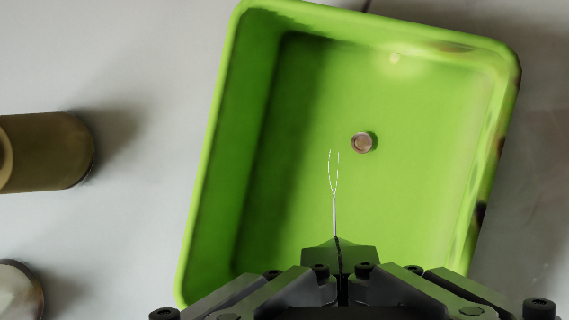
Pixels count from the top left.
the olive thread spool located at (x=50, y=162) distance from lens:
31 cm
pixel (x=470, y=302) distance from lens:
13 cm
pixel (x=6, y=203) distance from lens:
37 cm
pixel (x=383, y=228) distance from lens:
30 cm
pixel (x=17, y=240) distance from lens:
37 cm
